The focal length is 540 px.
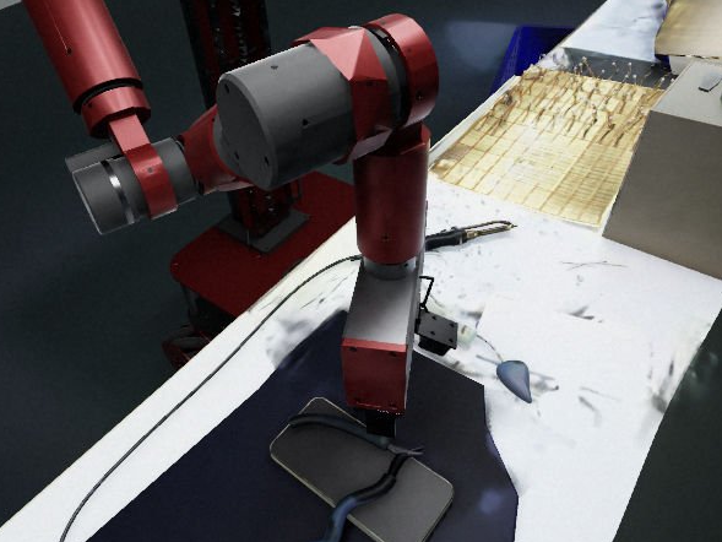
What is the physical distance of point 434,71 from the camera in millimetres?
285

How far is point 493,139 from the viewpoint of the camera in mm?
911

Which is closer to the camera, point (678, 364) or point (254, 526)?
point (254, 526)

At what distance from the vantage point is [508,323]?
0.63 meters

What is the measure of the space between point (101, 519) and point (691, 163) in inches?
27.45

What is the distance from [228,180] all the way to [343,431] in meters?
0.26

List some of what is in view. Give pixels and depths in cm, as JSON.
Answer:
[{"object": "dark phone", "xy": [327, 465], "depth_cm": 49.3}, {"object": "large box", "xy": [678, 198], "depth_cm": 64.8}, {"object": "dark handled pliers", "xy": [362, 496], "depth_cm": 46.4}, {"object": "yellow grid board", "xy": [543, 139], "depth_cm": 90.3}]

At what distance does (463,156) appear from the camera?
34.49 inches

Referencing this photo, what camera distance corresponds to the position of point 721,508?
48.5 centimetres

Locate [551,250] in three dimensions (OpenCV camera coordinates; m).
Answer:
(0.237, -0.025, 0.719)

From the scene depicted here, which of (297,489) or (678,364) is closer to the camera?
(297,489)

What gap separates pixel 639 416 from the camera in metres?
0.55

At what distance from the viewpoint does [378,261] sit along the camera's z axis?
371 millimetres

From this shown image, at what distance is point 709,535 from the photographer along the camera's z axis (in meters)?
0.47

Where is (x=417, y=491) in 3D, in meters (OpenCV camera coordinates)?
(0.048, 0.194, 0.476)

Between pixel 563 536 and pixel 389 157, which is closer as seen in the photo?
pixel 389 157

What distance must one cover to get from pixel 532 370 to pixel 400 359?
0.943 feet
